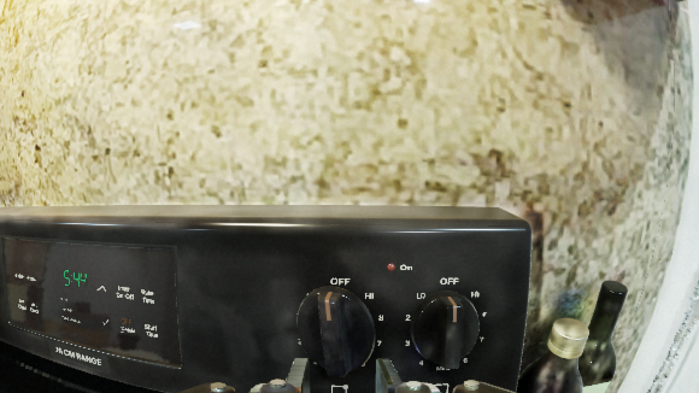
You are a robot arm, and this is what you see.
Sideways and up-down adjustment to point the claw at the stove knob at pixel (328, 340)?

0.8 cm to the left and 0.6 cm up in the end effector's frame.

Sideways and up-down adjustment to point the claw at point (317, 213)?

1.6 cm to the left and 8.6 cm up in the end effector's frame.

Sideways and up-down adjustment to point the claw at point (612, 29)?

27.1 cm to the right and 26.7 cm up in the end effector's frame.

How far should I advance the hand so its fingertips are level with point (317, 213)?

Around 9.2 cm to go.

